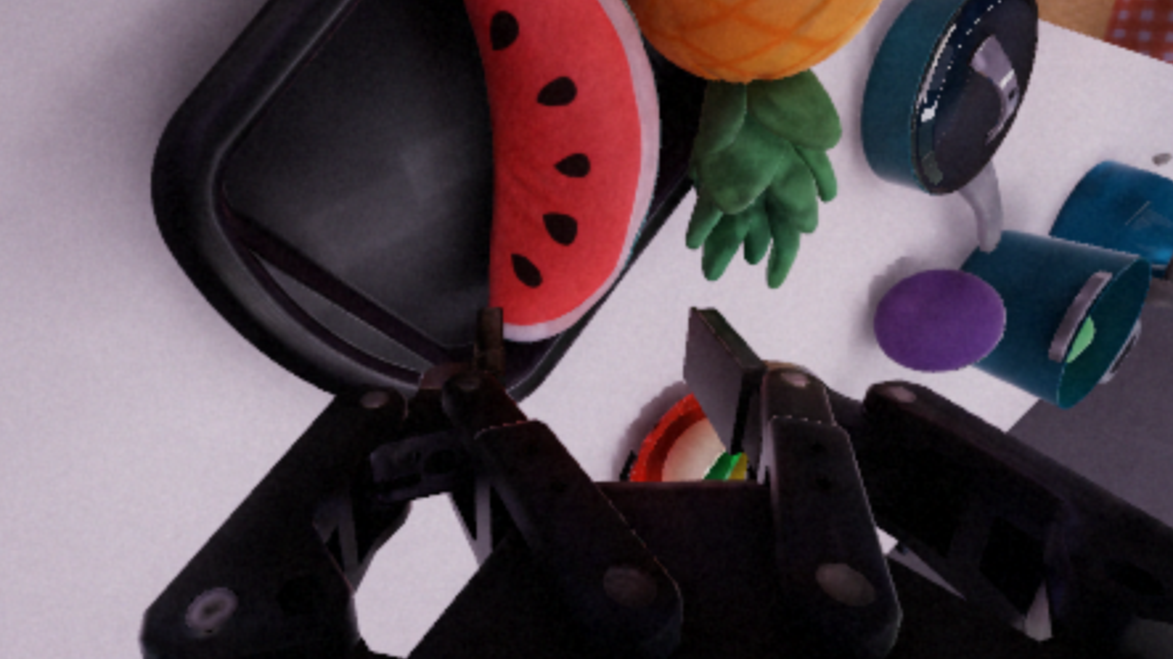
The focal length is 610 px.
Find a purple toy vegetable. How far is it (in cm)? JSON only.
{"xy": [970, 326], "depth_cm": 36.9}
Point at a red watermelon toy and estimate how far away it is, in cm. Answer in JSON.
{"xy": [554, 258], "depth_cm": 19.5}
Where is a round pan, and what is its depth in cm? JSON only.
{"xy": [959, 138], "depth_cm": 32.0}
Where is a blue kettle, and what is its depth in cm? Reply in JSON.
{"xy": [1142, 215], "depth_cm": 47.9}
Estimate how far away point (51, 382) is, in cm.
17.7
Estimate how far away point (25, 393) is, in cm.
17.4
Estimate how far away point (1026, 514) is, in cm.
9.4
